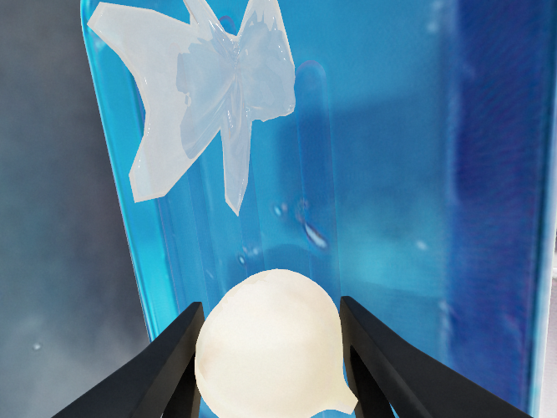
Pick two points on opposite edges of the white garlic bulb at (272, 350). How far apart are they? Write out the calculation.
Real size ≈ 4.0 cm
Opposite edges: (194, 368), (341, 335)
Size in the image = √((341 − 194)² + (368 − 335)²) = 151 px
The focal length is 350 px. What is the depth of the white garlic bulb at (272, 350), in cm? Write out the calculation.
Depth = focal length × real size ÷ size in the image = 350 × 4.0 ÷ 151 = 9.3 cm
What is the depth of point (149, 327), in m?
0.267
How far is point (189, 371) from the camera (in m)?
0.100
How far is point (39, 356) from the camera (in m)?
0.266
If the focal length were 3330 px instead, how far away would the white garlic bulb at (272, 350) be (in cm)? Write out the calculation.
Depth = focal length × real size ÷ size in the image = 3330 × 4.0 ÷ 151 = 88.2 cm
